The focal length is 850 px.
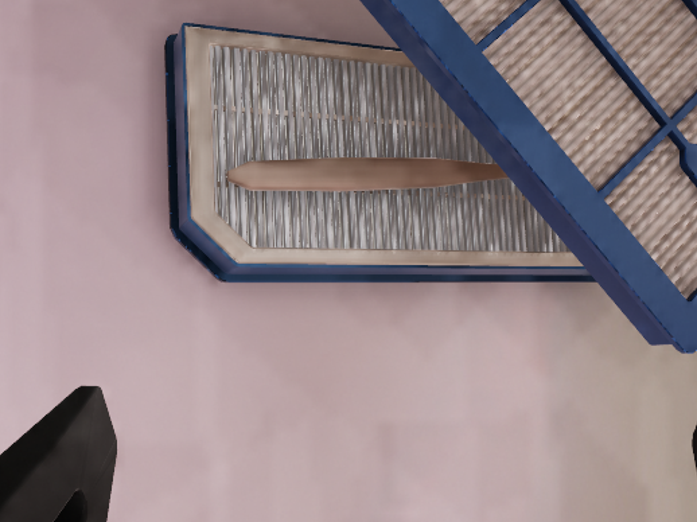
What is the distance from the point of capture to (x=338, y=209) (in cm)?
29.2

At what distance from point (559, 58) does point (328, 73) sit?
0.297ft

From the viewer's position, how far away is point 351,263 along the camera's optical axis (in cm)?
29.0

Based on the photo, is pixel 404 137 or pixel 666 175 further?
pixel 404 137

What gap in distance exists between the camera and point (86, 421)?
0.118 m

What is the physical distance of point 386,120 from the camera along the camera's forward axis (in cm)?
30.5

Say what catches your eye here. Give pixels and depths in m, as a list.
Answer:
- blue filter (681, 119): 0.242 m
- long wooden brush (254, 175): 0.273 m

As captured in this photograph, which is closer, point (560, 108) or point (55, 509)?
point (55, 509)

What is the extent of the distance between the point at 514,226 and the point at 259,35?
11.5 centimetres

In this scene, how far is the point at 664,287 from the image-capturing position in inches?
9.18

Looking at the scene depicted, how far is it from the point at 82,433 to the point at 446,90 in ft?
0.509

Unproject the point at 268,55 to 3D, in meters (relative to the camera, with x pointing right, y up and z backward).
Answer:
(-0.027, 0.070, -0.293)

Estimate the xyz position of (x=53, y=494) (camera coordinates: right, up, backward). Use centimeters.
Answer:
(-3.7, -2.9, -10.6)

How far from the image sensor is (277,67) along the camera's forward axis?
0.293m

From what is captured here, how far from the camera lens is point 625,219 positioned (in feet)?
0.780

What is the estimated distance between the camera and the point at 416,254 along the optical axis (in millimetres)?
299

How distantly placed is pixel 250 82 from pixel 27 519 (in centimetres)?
21.1

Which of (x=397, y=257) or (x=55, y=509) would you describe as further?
(x=397, y=257)
